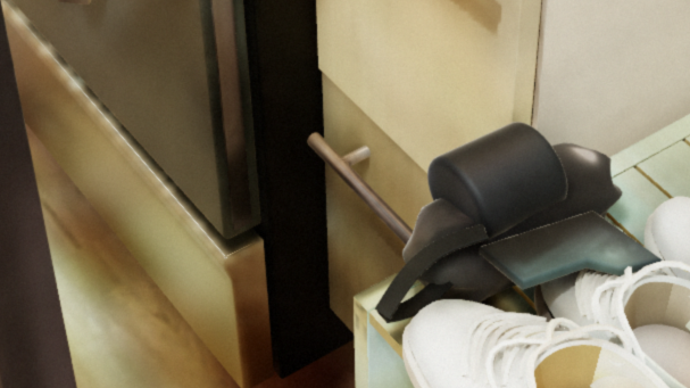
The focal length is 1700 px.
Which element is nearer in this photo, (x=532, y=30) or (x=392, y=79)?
(x=532, y=30)

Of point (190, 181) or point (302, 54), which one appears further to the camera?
point (190, 181)

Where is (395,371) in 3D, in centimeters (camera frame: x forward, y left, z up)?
(117.4, -3.4, -12.2)

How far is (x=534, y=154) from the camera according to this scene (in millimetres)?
1080

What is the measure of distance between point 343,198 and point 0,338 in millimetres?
426

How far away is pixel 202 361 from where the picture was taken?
1.65 meters

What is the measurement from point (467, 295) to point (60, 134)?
0.74m

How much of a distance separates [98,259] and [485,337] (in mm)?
798

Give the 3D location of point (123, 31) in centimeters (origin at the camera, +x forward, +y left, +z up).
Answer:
(141.7, 18.5, 13.5)

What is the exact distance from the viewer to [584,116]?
116.9cm

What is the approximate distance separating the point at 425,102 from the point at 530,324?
239mm

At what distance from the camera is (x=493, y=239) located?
1.08m

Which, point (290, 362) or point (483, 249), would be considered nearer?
point (483, 249)

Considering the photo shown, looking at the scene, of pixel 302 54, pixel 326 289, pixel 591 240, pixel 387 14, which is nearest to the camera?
pixel 591 240

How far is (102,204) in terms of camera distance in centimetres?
170.6

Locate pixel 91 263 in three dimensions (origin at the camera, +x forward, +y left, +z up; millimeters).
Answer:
(1745, 260, -71)

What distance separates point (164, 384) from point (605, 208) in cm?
64.6

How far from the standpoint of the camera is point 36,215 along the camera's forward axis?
1.04 metres

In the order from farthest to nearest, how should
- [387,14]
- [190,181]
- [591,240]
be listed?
[190,181] → [387,14] → [591,240]

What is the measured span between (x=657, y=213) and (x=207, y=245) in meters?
0.47

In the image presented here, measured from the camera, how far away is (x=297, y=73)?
1.35 metres

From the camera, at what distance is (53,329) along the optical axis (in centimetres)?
111.5

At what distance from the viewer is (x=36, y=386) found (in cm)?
112.8
